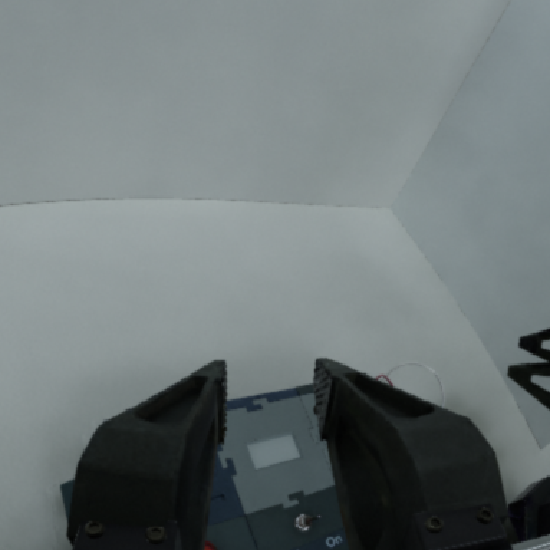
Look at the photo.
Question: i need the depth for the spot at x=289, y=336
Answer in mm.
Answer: 586

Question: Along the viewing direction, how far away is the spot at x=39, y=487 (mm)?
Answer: 332

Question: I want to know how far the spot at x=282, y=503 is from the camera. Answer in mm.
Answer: 343

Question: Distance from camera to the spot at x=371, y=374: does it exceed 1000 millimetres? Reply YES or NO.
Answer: NO

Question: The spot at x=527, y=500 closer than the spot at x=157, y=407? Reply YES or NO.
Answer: NO

